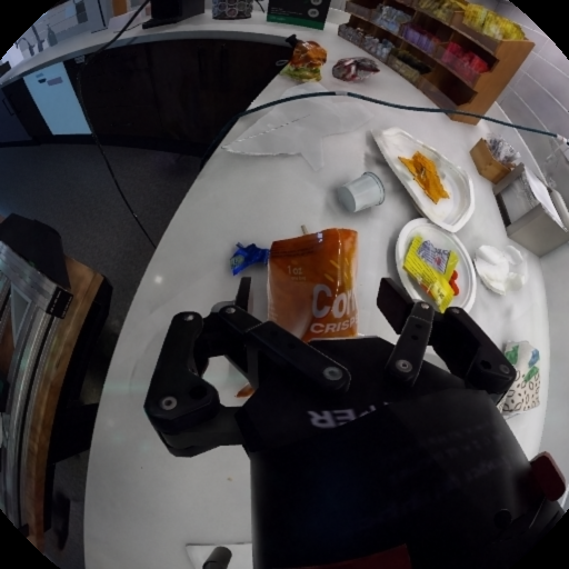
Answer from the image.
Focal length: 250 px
i need the depth for the plate @ <455, 219>
(in cm) 32.6
Say whether the spot at pixel <353, 189> is located less than 17 cm from the camera that shot this. (Y/N) N.
Please determine whether the spot at pixel <453, 310> is closer to the camera than the clear plastic packaging @ <278, 133>. (Y/N) Y.
From the camera's point of view, is the torn yellow wrapper @ <419, 265> or the spot at pixel <351, 346> farther away? torn yellow wrapper @ <419, 265>
Say whether the napkin holder @ <539, 235> is located less than 20 cm from the camera that shot this. (Y/N) N.
I'm trying to tell which is farther from the camera, the spot at pixel <471, 320> or the spot at pixel <49, 367>. spot at pixel <49, 367>
